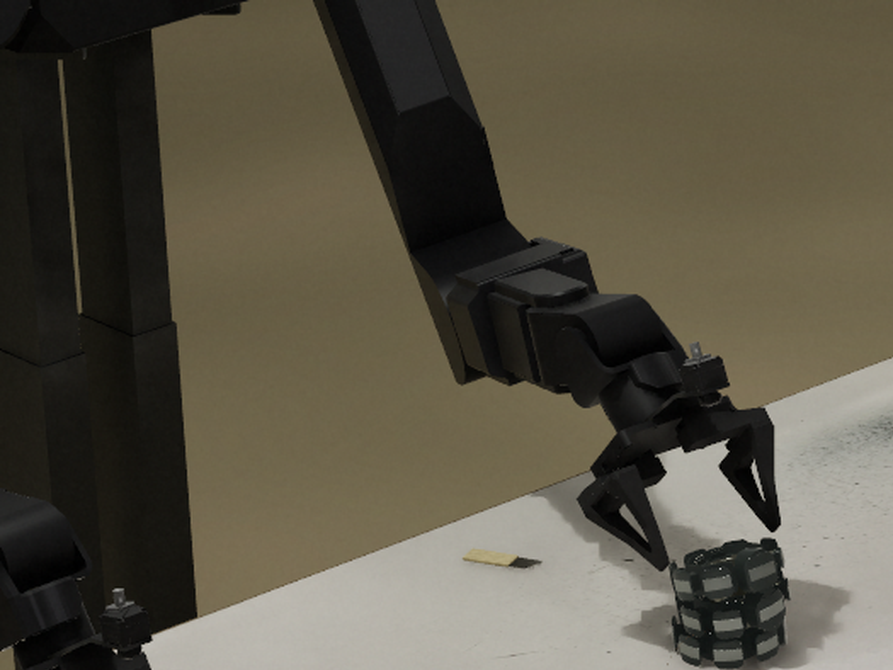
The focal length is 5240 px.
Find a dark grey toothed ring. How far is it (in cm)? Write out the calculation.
Position in the image: (759, 575)
Opposite edges: (670, 577), (784, 561)
Size in the image = √((784 − 670)² + (577 − 561)²) = 115 px
Physical size ≈ 8.5 cm
Distance from the camera = focal length × physical size ÷ size in the image = 5240 × 8.5 ÷ 115 = 387.3 cm
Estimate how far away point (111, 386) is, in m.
4.368
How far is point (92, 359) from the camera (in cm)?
437.6
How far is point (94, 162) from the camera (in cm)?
428.8
